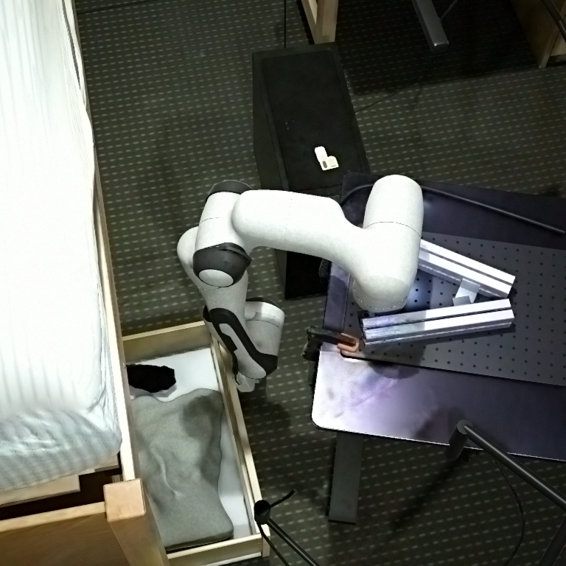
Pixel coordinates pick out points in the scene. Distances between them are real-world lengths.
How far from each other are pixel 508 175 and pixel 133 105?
1.196m

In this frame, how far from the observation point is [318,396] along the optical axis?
199.4 cm

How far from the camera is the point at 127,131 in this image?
318.3cm

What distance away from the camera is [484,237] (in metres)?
2.170

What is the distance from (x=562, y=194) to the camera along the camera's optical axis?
310.4 centimetres

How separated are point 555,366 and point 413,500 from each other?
77.7 cm

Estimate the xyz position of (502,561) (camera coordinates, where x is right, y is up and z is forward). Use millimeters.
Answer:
(560, -708, 2585)

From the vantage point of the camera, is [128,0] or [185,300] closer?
[185,300]

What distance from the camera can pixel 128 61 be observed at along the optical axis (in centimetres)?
331.3

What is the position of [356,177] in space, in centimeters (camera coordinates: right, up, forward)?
(16.1, 23.3, 223.6)

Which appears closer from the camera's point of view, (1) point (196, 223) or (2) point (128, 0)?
(1) point (196, 223)

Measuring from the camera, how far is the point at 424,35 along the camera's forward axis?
3.387 metres

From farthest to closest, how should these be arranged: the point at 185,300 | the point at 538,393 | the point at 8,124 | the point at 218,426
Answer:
the point at 185,300, the point at 218,426, the point at 538,393, the point at 8,124

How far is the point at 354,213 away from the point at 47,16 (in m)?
0.749

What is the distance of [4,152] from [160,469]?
3.474 ft

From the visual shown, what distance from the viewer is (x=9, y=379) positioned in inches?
58.93

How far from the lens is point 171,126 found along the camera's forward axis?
10.484 ft
